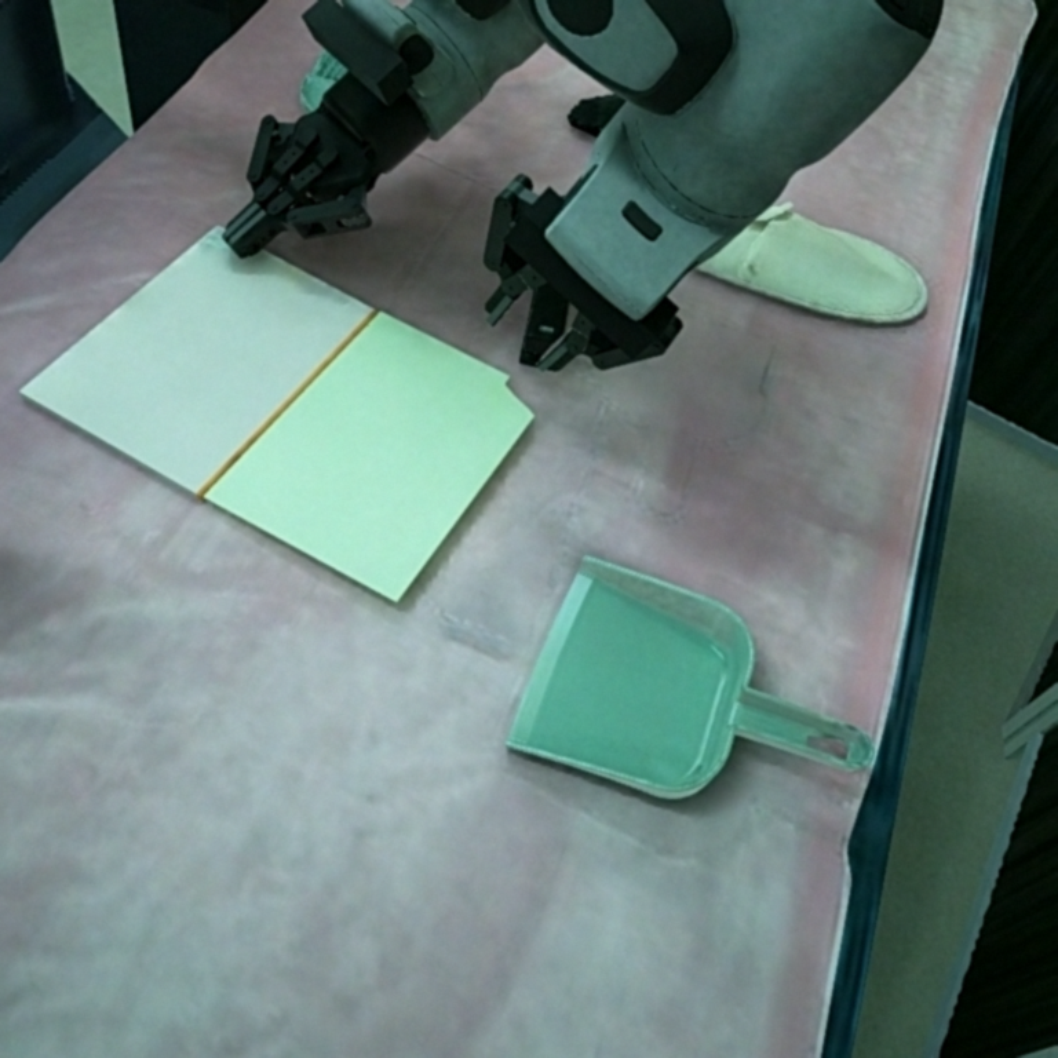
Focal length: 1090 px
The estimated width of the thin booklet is 299 millimetres.
